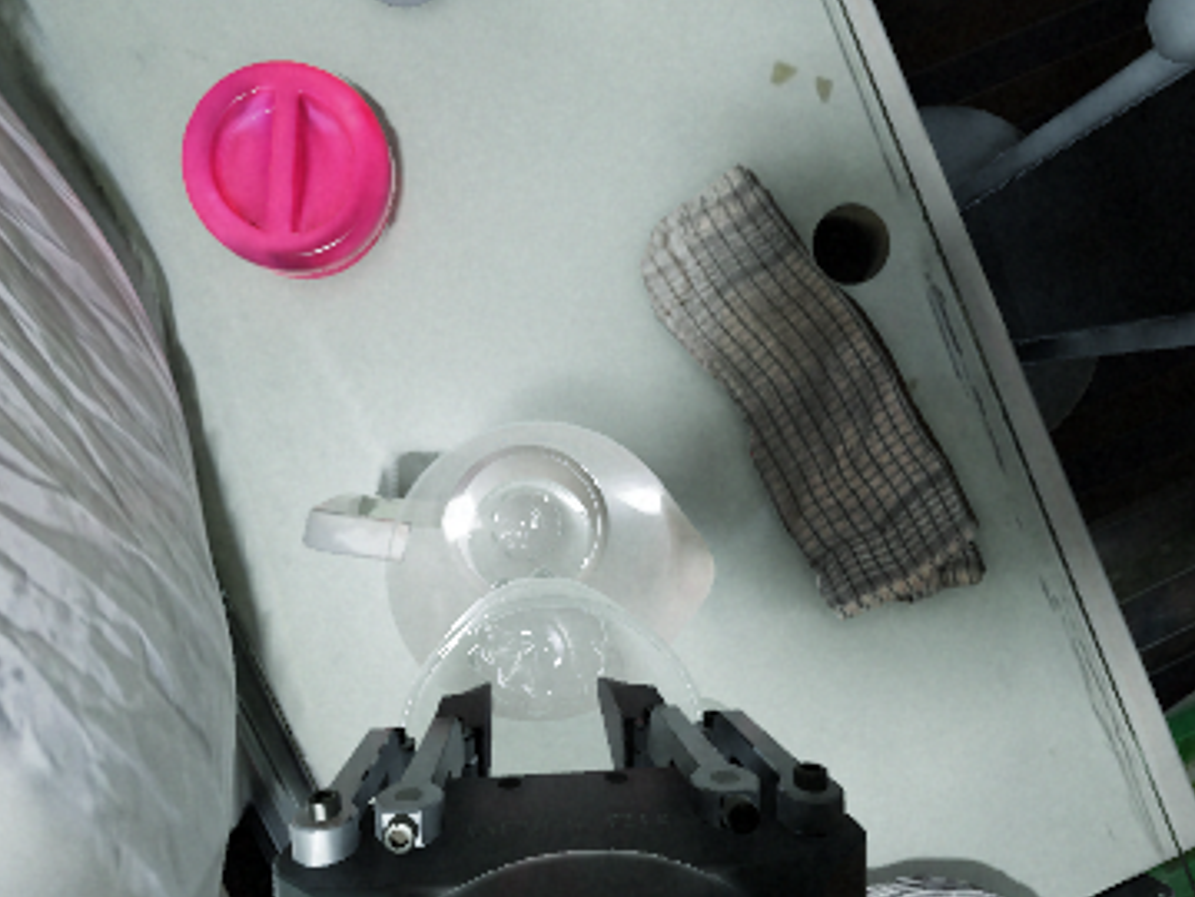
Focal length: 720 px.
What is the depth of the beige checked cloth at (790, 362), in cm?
54.7
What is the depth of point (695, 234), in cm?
53.2
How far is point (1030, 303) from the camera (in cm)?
70.5
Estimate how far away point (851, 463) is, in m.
0.546
